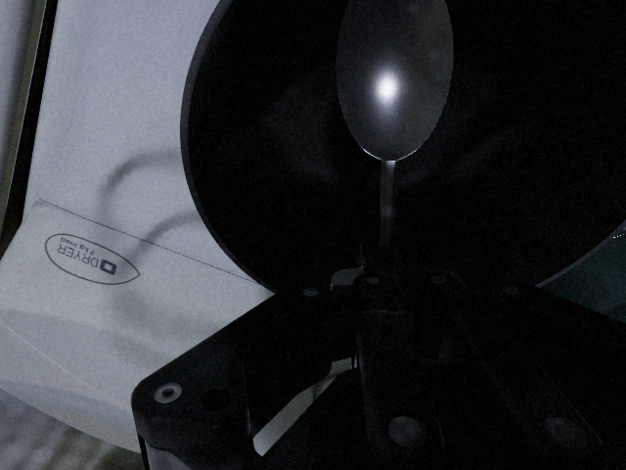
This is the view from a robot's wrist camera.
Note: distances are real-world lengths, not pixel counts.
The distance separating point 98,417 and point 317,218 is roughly 0.222 m.
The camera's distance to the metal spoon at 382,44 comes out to 0.140 m.
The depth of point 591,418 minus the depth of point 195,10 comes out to -0.149 m.
